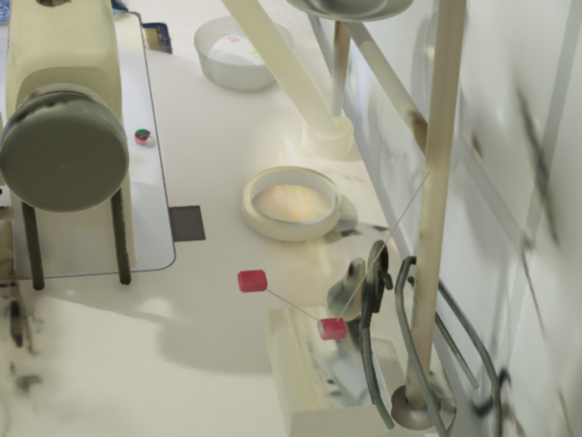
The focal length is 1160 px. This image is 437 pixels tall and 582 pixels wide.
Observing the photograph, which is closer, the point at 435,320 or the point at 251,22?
the point at 435,320

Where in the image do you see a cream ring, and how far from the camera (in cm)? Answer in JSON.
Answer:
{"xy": [274, 232], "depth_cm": 107.0}

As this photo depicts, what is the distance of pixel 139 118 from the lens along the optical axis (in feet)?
3.994

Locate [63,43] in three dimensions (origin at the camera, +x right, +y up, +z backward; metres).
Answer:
(-0.179, 0.137, -0.909)

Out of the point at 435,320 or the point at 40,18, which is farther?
the point at 40,18

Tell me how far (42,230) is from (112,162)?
14.4 cm

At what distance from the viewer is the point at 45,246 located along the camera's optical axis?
999 mm

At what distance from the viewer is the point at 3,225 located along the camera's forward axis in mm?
1068

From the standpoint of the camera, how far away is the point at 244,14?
3.630 feet

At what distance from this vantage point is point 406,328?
811 millimetres

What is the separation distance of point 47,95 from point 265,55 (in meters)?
0.315

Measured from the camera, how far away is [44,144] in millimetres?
859

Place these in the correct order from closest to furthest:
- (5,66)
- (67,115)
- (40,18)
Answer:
(67,115)
(40,18)
(5,66)

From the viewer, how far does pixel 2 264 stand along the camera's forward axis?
1025mm

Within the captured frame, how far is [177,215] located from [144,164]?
8.8cm

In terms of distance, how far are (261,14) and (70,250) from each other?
29.7 centimetres

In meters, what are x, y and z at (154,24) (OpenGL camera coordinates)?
(-0.163, 0.231, -1.375)

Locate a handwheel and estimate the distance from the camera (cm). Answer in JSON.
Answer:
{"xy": [62, 144], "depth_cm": 86.1}

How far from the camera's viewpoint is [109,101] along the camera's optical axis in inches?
36.48
